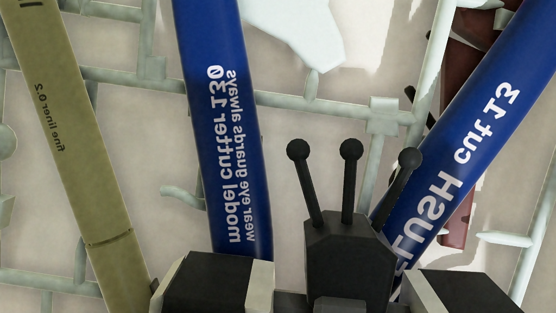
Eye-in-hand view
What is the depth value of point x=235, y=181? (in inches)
3.1 inches.
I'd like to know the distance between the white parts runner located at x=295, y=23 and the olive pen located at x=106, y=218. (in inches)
2.1 inches.
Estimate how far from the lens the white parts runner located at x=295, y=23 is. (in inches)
3.1 inches.
